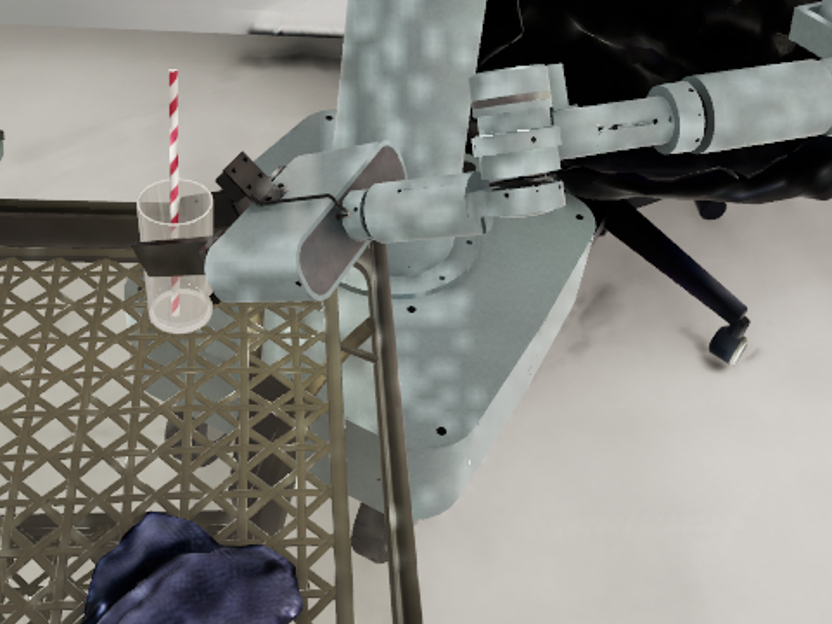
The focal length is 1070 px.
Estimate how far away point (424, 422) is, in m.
1.26
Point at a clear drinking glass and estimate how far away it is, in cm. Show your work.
Position in the image: (189, 206)
Opposite edges: (136, 211), (212, 205)
Size in pixels = sqrt((212 - 136)^2 + (211 - 205)^2) = 76 px
True size: about 6.1 cm
Depth = focal length * true size / size in pixels = 1070 * 6.1 / 76 = 85.9 cm
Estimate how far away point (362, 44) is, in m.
1.23
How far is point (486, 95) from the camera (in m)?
0.66
